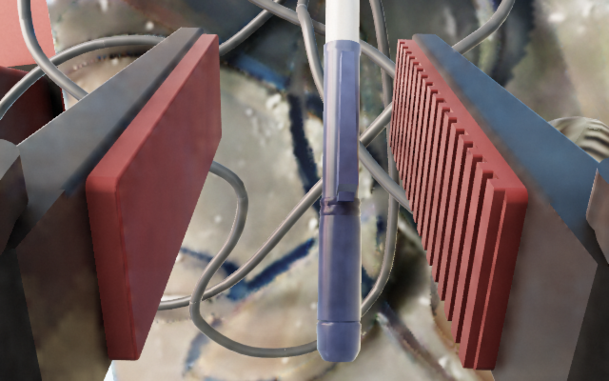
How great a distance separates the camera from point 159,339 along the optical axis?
0.326m

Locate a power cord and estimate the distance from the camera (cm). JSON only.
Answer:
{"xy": [235, 347], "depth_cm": 30.6}

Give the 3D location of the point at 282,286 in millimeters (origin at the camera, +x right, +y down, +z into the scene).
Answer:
(-12, 50, 324)

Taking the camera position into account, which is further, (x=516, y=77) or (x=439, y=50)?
(x=516, y=77)

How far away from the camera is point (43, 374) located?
0.158ft

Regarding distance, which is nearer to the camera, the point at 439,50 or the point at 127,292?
the point at 127,292

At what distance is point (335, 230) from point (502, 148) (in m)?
0.054

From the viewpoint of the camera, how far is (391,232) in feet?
1.016

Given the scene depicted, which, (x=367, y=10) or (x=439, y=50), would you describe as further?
(x=367, y=10)

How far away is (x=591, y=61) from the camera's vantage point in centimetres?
31.4

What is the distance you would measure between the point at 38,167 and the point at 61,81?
0.720ft

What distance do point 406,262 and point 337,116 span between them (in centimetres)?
21.6

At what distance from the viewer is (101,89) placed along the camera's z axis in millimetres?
79

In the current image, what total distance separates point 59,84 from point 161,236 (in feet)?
0.683

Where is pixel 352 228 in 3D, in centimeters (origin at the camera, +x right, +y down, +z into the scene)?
(0.9, 0.7, 11.6)

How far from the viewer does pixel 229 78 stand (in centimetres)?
31.6

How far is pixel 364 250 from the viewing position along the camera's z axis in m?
0.322

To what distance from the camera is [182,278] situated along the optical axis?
324 millimetres
